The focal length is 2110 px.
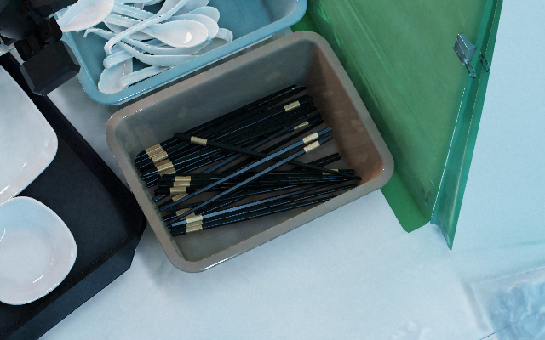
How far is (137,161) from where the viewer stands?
2.618 metres

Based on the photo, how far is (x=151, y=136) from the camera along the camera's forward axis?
2609 millimetres

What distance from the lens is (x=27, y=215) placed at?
257.4 centimetres

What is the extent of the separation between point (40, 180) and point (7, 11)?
298 millimetres

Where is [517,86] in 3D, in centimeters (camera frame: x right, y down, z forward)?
(31.3, -10.7, 269.5)

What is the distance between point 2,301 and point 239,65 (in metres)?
0.406

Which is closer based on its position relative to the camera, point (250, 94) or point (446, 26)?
point (446, 26)

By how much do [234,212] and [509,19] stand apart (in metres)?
0.450

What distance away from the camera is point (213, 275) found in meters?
2.580

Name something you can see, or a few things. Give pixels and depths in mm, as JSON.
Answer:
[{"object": "white spoon", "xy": [194, 30], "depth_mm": 2642}, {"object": "chopstick", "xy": [219, 146], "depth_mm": 2619}, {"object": "black chopsticks", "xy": [193, 129], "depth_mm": 2638}, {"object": "brown bin", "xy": [335, 103], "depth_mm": 2613}]

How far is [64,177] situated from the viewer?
8.573 ft

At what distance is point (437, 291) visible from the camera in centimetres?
258.7

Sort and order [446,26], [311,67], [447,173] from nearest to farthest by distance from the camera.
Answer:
[446,26] < [447,173] < [311,67]

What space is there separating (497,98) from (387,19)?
1.077 feet

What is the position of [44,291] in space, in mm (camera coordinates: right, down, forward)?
(-273, 146, 2526)

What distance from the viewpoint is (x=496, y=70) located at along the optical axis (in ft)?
8.864

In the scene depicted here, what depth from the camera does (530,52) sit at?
106.84 inches

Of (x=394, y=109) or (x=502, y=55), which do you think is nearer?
(x=394, y=109)
